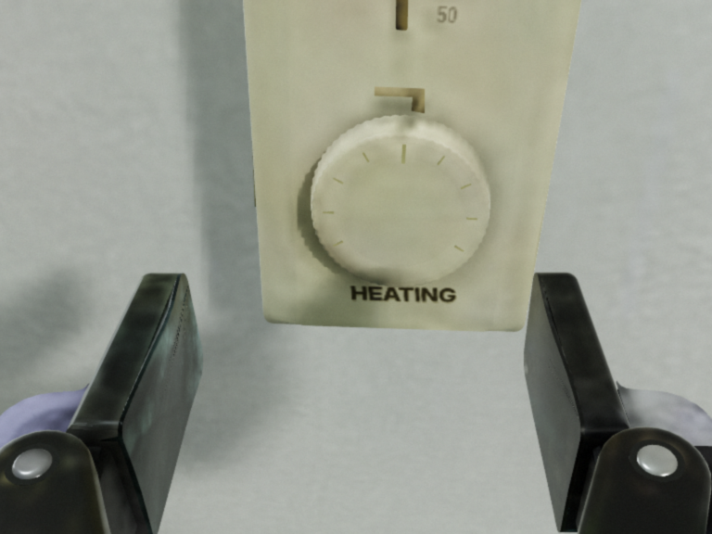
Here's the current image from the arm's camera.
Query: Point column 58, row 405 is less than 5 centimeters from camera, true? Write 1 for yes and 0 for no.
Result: 0
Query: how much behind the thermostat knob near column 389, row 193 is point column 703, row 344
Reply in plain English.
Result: Compared with the thermostat knob near column 389, row 193, point column 703, row 344 is farther from the lens by 7.9 centimeters.
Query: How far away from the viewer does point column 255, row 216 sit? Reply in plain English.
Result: The estimated depth of point column 255, row 216 from the camera is 22.6 centimeters.
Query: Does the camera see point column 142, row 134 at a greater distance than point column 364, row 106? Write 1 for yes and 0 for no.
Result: 1
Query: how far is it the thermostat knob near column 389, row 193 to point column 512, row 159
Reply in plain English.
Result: The distance from the thermostat knob near column 389, row 193 to point column 512, row 159 is 2.9 centimeters.
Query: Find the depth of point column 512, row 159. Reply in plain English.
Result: The image puts point column 512, row 159 at a depth of 16.7 centimeters.
